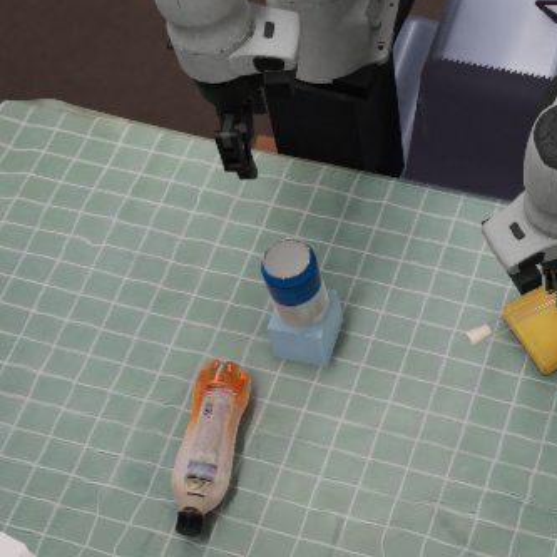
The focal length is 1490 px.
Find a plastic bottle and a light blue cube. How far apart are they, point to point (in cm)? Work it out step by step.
Plastic bottle: at (223, 393), depth ≈ 173.3 cm
Light blue cube: at (321, 347), depth ≈ 177.5 cm
Difference in the image plane ≈ 12.3 cm
Depth difference = 177.5 − 173.3 = 4.2 cm
Total distance = √(difference in the image plane² + depth difference²) = √(12.3² + 4.2²) = 13.0 cm
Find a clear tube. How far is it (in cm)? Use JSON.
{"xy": [527, 310], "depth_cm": 175.4}
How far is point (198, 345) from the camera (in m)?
1.838
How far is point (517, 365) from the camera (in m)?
1.803
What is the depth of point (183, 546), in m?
1.695
